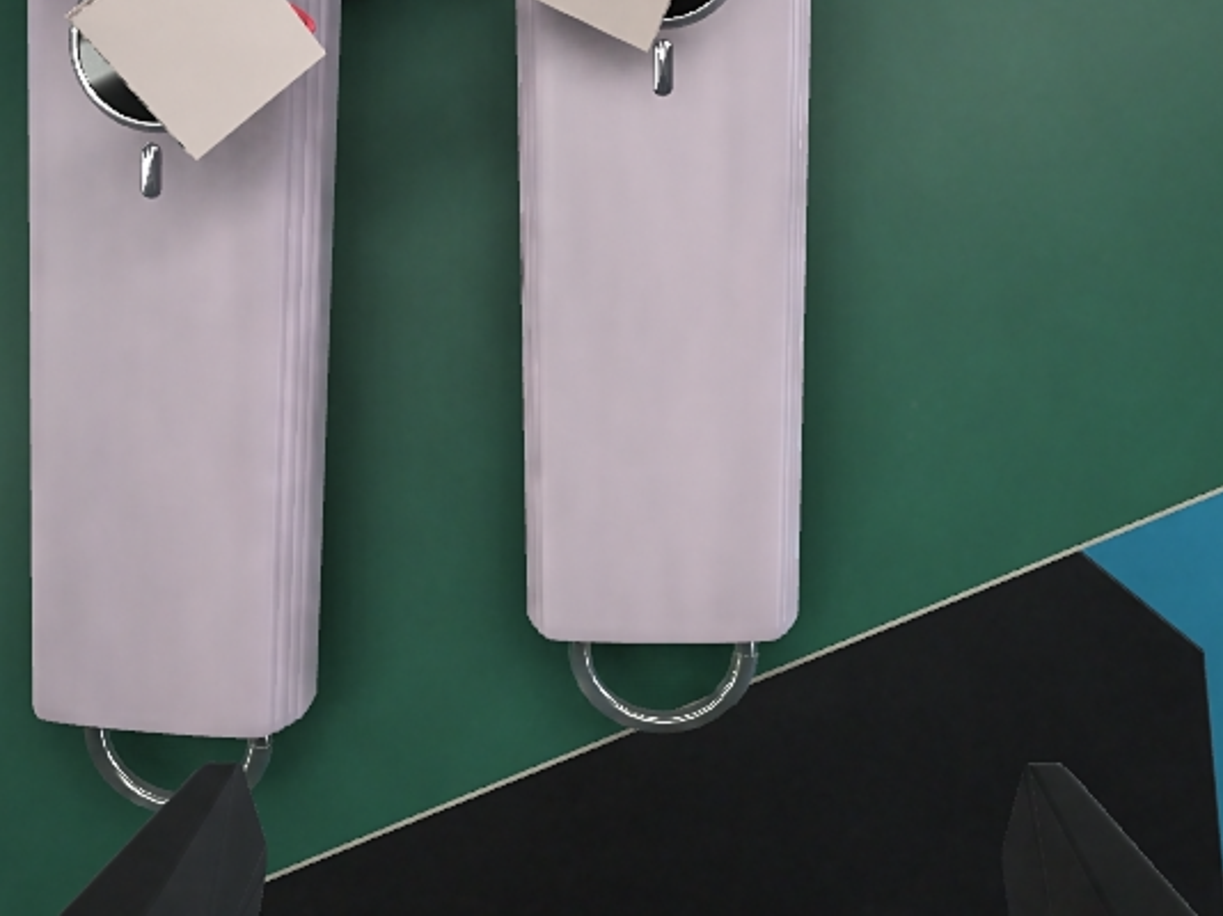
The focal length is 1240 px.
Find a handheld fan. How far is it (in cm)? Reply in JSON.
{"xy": [619, 530], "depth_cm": 18.0}
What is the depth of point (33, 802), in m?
0.21
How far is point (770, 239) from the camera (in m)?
0.17
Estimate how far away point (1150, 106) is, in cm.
20.4
